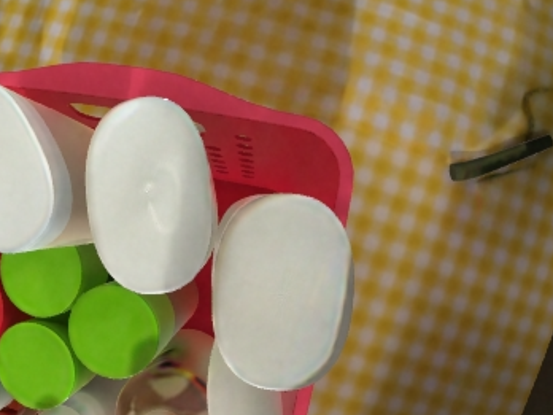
The scene depth at the spot at pixel x=283, y=37 is thirty-three centimetres.
Of the two, the spot at pixel x=502, y=102 and the spot at pixel x=175, y=205, the farther is the spot at pixel x=502, y=102.
The straight-line distance between the spot at pixel x=83, y=277 and the spot at pixel x=502, y=102 is thirty centimetres.
Between the spot at pixel x=372, y=261 and the spot at pixel x=83, y=277, the one lying at greater depth is the spot at pixel x=372, y=261.
In camera coordinates, the spot at pixel x=534, y=306 has a depth of thirty-two centimetres.
